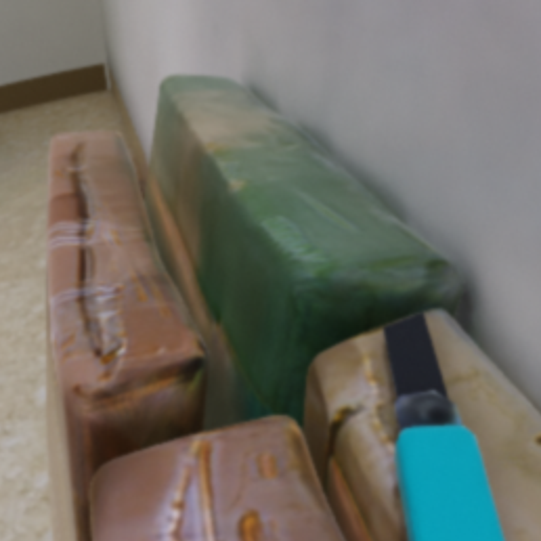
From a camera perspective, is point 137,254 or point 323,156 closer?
point 137,254

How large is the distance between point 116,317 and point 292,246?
86 millimetres

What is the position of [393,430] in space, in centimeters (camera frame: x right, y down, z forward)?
(4.2, 5.5, 22.7)

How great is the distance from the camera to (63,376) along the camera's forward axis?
0.280 m

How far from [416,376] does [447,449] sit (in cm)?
4.6

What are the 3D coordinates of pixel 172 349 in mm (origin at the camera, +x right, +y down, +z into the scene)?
(-41, 32, 281)

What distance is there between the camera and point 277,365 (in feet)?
0.990

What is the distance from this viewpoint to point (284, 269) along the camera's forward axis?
29.3 cm

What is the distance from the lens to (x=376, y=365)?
25.7cm

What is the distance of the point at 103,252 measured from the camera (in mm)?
378

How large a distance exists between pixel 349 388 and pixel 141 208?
0.236 m

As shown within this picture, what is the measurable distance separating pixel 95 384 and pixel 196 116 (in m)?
0.282

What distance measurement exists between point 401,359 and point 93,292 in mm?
162

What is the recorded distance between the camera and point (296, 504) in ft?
0.636

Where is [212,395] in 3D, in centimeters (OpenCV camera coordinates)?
(-3.3, 7.1, 38.5)

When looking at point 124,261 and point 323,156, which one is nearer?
point 124,261

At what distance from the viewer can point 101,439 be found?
0.274m

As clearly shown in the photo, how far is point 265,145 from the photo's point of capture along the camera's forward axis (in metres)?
0.437

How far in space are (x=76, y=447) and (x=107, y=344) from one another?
4.6 centimetres

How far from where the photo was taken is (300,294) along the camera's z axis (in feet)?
0.939
